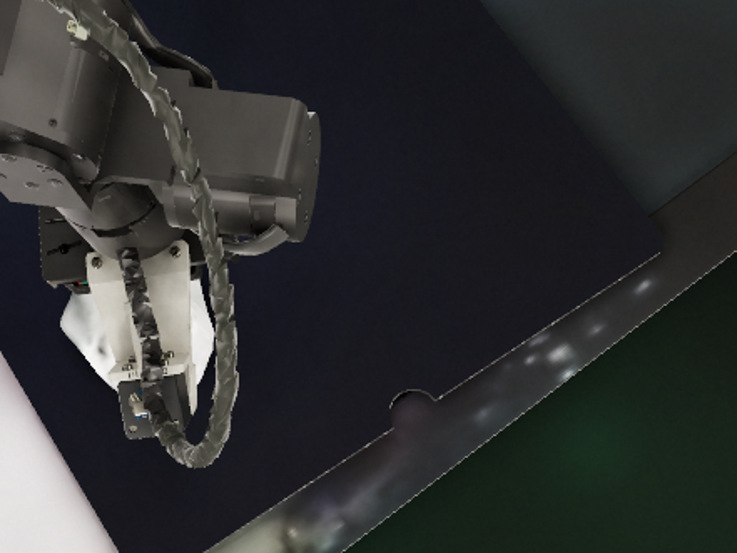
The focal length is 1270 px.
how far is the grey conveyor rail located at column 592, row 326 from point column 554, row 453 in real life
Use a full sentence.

The actual distance between point column 554, row 453 and the grey conveyor rail located at column 592, row 326 is close to 81 mm.

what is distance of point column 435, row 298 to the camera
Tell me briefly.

Point column 435, row 298 is at a depth of 779 mm.

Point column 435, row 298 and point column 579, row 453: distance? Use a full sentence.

The distance separating point column 435, row 298 and point column 579, row 453 is roughly 128 mm.

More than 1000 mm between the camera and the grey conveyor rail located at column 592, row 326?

No

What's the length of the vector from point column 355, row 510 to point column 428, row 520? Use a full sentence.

The segment joining point column 355, row 510 and point column 428, row 520 has a length of 48 mm.

